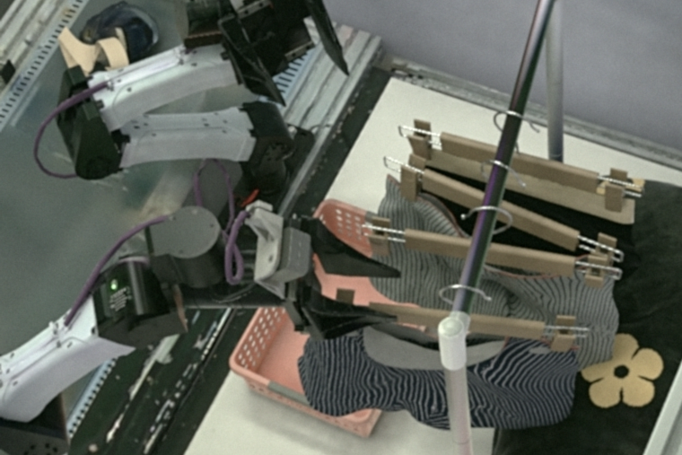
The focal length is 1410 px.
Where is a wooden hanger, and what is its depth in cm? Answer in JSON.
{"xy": [478, 326], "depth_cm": 148.9}
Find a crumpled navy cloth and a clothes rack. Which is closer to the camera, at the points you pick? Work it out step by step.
Crumpled navy cloth: pixel (118, 47), depth: about 216.0 cm
Clothes rack: pixel (542, 27), depth: about 154.9 cm
Comparison: 154.9 < 216.0
Closer: clothes rack
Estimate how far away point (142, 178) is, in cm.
214.9
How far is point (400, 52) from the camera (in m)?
2.263
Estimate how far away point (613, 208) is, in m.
1.577
